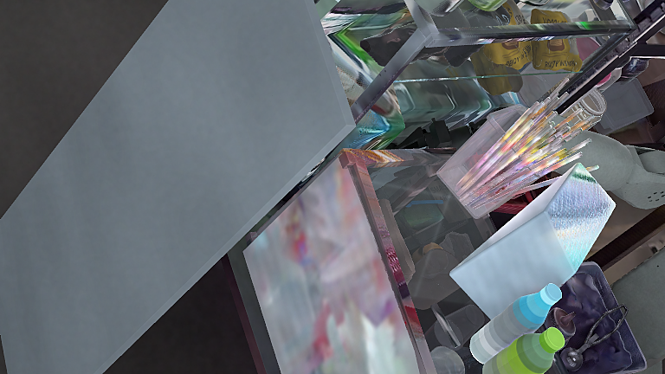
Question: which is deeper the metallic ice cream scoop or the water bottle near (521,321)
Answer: the metallic ice cream scoop

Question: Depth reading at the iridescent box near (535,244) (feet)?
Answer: 6 ft

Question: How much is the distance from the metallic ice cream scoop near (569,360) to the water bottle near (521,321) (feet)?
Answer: 2 ft

